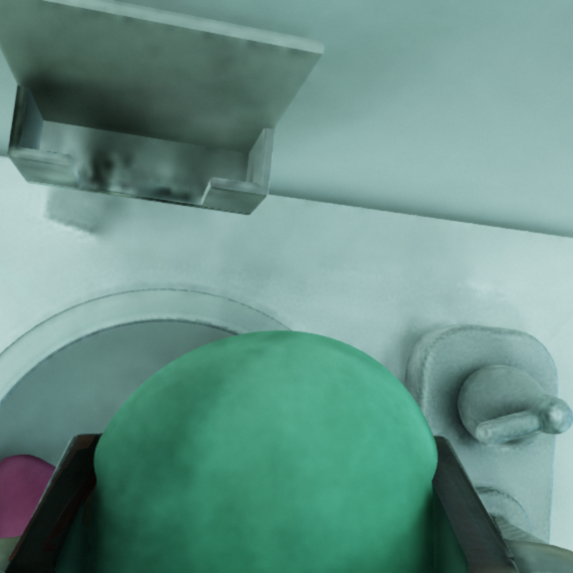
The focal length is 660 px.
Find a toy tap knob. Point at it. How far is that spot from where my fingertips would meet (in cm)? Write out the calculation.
Where the fingertips would meet: pixel (261, 472), depth: about 12.3 cm
Toy tap knob: pixel (507, 418), depth: about 21.5 cm
Forward = object depth - fingertip depth = 21.5 - 12.3 = 9.2 cm
Right of the fingertips: about 8.0 cm
Down from the fingertips: about 0.8 cm
Total distance = sqrt(forward^2 + right^2 + down^2) = sqrt(9.2^2 + 8.0^2 + 0.8^2) = 12.2 cm
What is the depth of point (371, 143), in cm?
19.7
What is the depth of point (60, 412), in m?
0.281
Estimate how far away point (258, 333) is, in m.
0.113
